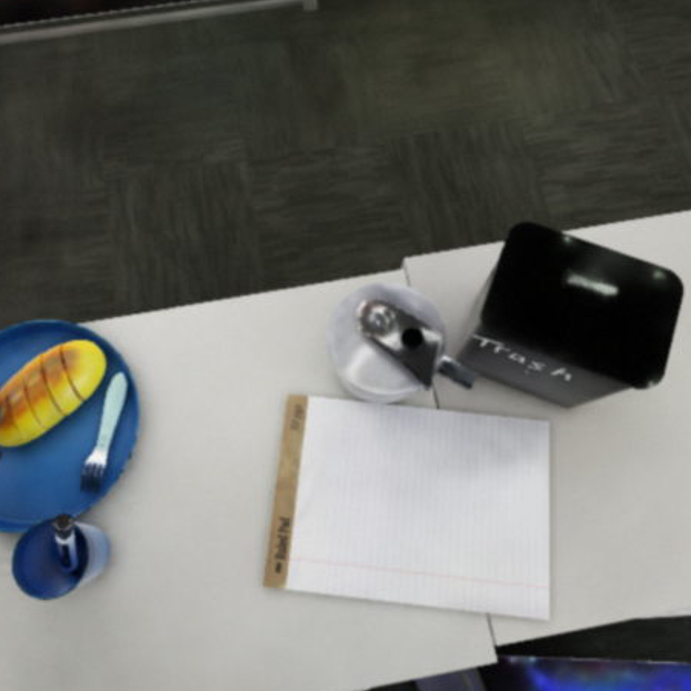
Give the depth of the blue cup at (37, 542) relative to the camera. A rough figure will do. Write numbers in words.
fifty-six centimetres
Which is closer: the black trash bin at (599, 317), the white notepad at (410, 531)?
the black trash bin
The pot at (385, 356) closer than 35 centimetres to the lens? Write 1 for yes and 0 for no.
0
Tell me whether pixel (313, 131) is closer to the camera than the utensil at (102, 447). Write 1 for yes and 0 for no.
0
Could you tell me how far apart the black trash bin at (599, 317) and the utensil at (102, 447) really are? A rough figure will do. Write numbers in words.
fifty-five centimetres
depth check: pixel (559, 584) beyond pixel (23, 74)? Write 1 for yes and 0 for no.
0
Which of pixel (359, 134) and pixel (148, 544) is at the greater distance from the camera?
pixel (359, 134)
